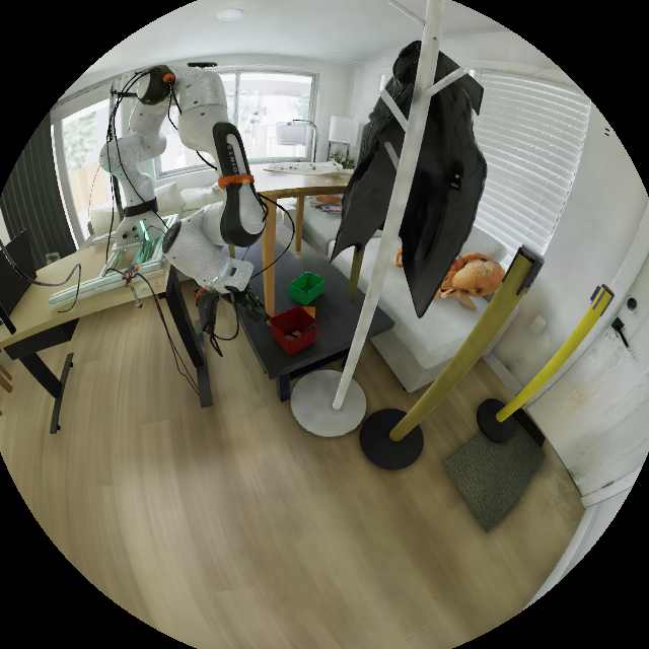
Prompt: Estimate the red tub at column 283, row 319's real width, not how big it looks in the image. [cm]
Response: 16.6 centimetres

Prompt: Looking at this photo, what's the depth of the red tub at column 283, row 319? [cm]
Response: 86.4 centimetres

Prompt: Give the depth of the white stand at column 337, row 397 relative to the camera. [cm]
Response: 105.1 centimetres

